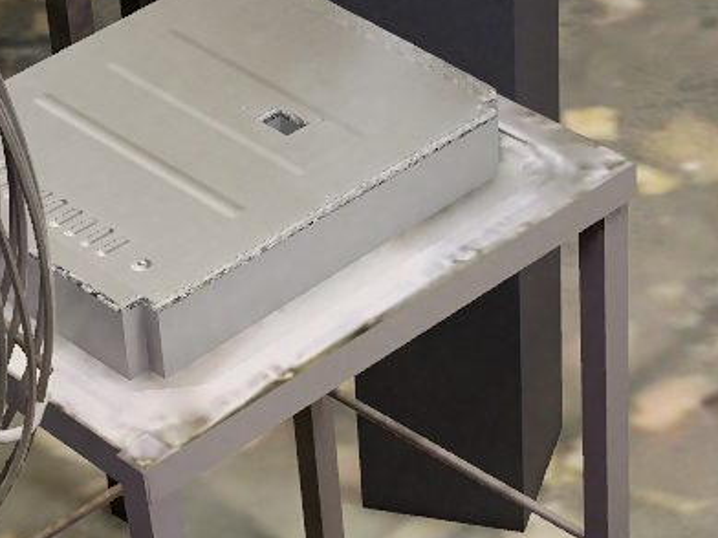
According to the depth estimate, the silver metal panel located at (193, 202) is 6ft from the camera.
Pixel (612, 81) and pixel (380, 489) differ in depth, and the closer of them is pixel (380, 489).
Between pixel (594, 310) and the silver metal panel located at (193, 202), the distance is 1ft.
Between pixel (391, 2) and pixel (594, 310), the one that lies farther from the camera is pixel (391, 2).
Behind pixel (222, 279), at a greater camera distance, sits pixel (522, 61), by 2ft.
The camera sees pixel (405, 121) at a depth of 6ft.
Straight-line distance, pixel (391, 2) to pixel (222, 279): 2ft.
